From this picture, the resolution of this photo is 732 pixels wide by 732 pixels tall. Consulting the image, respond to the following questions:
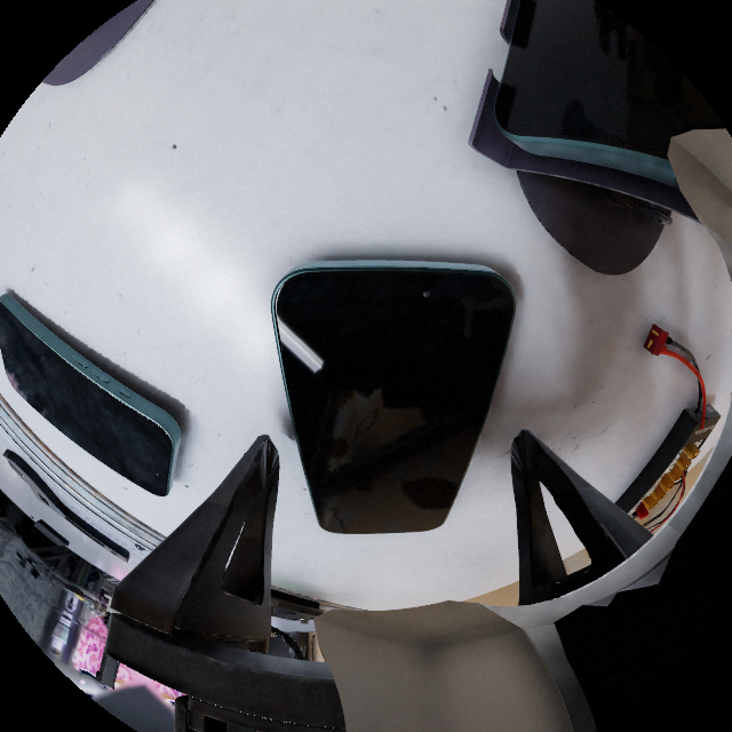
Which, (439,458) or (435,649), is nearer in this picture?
(435,649)

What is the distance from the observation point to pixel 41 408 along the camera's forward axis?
0.099 m

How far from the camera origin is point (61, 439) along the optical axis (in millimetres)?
127

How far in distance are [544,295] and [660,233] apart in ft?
0.227

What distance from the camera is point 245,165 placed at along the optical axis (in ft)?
0.216

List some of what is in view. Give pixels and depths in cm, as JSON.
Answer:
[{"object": "black phone", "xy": [382, 412], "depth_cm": 9.9}]

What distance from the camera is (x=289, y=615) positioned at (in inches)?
10.59

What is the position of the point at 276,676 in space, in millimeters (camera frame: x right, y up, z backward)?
(-15, -52, -28)

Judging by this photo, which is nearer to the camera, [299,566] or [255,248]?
[255,248]

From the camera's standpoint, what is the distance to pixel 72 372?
0.086 m

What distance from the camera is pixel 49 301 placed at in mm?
79

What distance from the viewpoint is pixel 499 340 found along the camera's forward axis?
84 millimetres

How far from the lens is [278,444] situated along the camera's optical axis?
122 millimetres

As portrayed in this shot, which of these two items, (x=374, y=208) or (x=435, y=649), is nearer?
(x=435, y=649)

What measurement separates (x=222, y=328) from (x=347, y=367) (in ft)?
0.149

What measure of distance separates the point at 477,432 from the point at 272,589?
0.307 meters

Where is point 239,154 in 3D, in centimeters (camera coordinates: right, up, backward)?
(-3.6, 6.0, -6.4)

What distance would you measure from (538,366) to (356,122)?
0.106 meters
